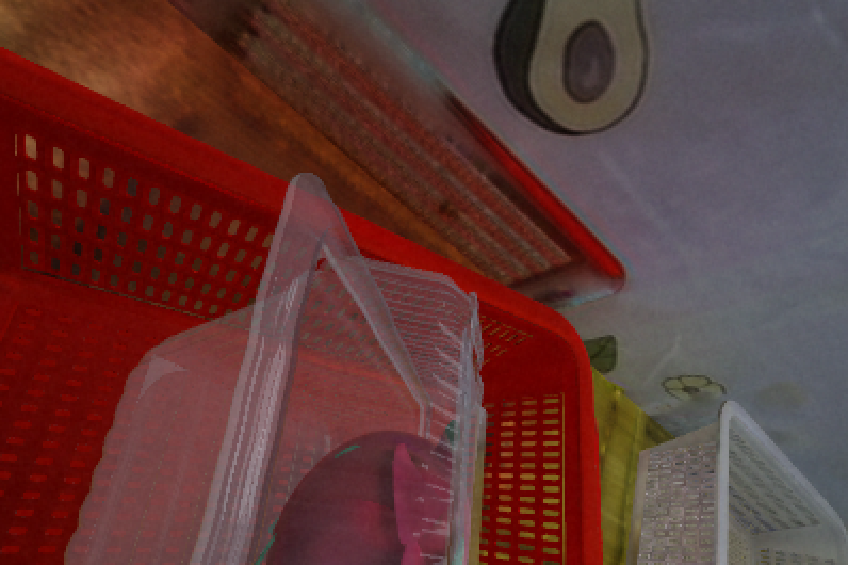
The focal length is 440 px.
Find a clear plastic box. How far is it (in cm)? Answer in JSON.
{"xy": [371, 482], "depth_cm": 8.0}
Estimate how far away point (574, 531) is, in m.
0.246
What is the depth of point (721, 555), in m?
0.331
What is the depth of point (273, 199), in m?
0.174
